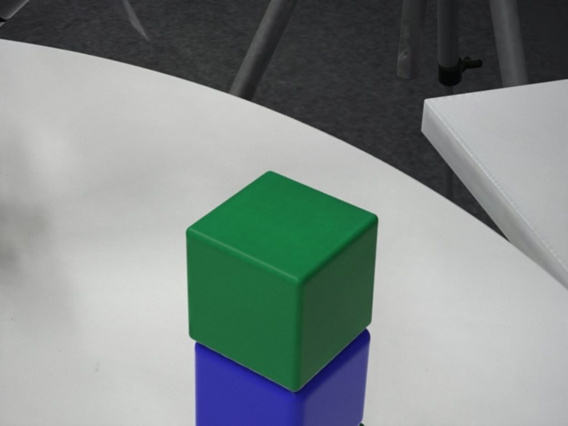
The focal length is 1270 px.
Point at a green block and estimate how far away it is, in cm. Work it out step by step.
Position in the image: (300, 273)
Edges: (241, 364), (315, 189)
Span in the image = sqrt((315 - 241)^2 + (364 - 189)^2) = 190 px
True span: about 6.8 cm
Distance = focal length * true span / span in the image = 1270 * 6.8 / 190 = 45.5 cm
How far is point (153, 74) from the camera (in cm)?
94.2
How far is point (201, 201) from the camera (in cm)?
80.7
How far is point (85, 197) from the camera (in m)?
0.81
